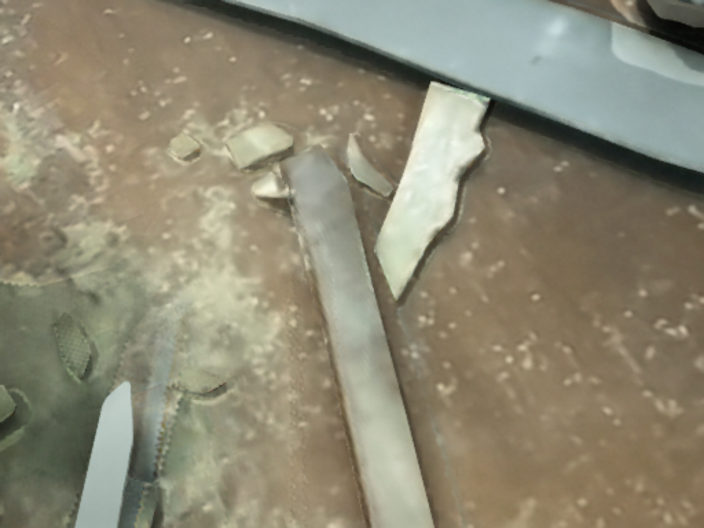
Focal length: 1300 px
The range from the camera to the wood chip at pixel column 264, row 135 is 11 in.
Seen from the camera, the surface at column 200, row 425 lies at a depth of 10 in.
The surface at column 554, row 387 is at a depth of 10 in.
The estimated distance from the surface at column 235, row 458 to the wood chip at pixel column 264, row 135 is 3 in.
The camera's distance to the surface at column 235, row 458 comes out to 10 in.
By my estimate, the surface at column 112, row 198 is 11 in from the camera.
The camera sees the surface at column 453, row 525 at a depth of 9 in.
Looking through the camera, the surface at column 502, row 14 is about 11 in away.
